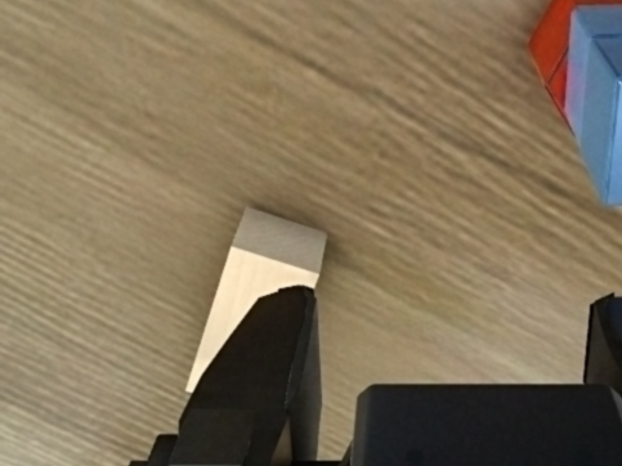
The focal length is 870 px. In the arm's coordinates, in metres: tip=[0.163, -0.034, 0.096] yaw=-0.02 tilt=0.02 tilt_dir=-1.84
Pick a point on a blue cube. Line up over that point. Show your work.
Blue cube: pixel (609, 25)
Spot straight below the gripper: (438, 105)
Error right in the picture ≈ 0.039 m
Error up in the picture ≈ 0.043 m
Picture right, in the arm's axes = (cos(yaw), sin(yaw)) = (cos(-0.02), sin(-0.02)) = (1.000, -0.020)
Picture up, in the arm's axes = (-sin(yaw), cos(yaw)) = (0.020, 1.000)
Move = error right × picture right + error up × picture up = 0.039 × (1.000, -0.020) + 0.043 × (0.020, 1.000) = (0.040, 0.042) m
New position = tip + move = (0.163, -0.034) + (0.040, 0.042) = (0.203, 0.008) m
Length of the move = √(0.040² + 0.042²) = 0.058 m
Already lined up (within 0.02 m)? 0.058 ≥ 0.02, so no
